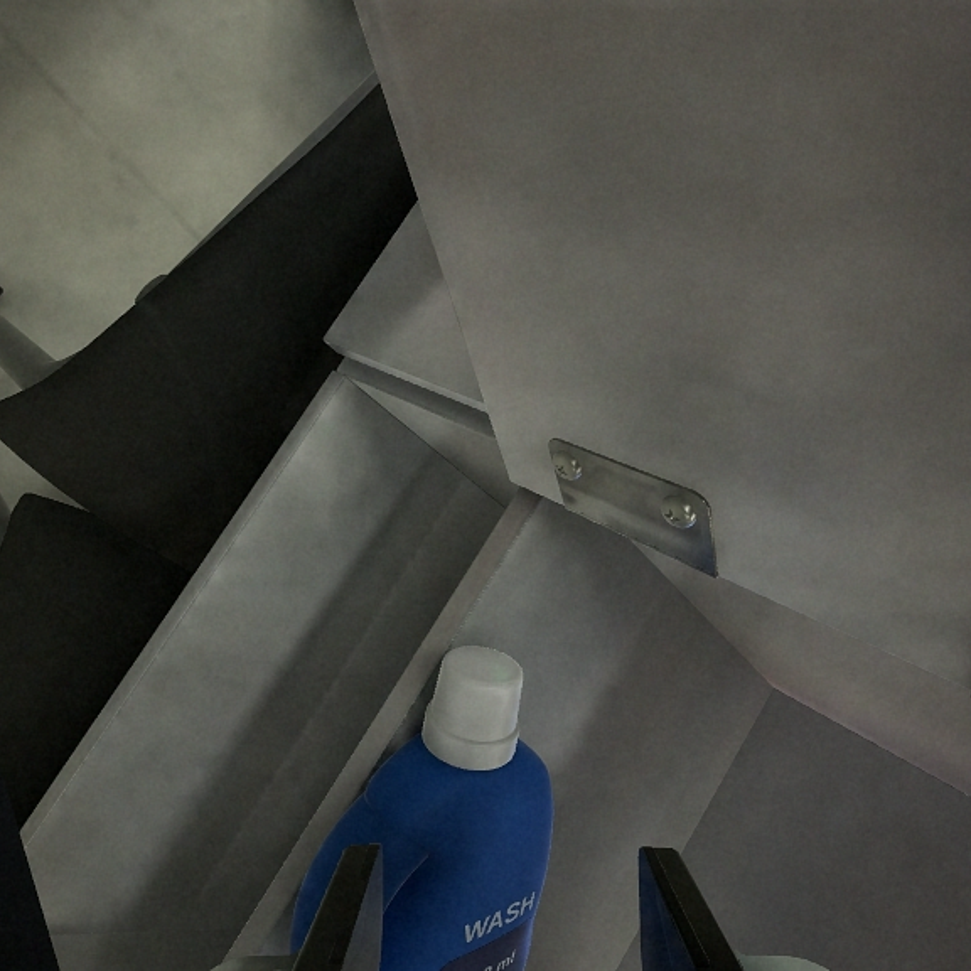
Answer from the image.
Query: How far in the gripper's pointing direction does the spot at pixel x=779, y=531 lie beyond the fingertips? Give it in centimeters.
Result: Something like 0.9 cm.
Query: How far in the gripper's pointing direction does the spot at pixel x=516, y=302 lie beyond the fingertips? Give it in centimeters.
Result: Something like 2.2 cm.
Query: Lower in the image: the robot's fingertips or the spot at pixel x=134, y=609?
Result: In the image, the robot's fingertips appear lower than the spot at pixel x=134, y=609.
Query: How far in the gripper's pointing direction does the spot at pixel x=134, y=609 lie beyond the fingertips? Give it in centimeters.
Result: Something like 20.4 cm.
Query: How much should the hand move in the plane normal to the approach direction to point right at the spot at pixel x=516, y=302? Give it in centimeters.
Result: To center the spot at pixel x=516, y=302 on the tool axis, the gripper moves 0.2 cm right and 11.2 cm up.
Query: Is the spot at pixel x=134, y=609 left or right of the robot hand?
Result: Left.
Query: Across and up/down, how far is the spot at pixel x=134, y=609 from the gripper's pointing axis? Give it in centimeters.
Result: Move the gripper 16.4 cm left and 2.4 cm up.
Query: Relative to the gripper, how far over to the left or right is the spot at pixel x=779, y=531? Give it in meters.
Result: About 0.052 m right, I think.
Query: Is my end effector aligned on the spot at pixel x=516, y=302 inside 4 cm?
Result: no
